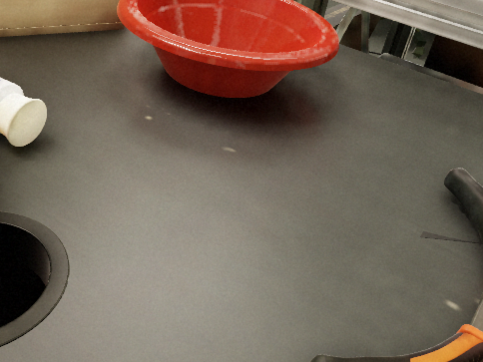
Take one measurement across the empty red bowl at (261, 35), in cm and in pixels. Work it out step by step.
True size ~ 15.5 cm
Edge pixels: (118, 18), (330, 60)
Size in the image = sqrt((330 - 118)**2 + (60 - 18)**2) = 216 px
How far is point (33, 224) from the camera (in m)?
0.279
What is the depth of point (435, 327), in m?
0.259
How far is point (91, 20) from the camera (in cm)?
49.7
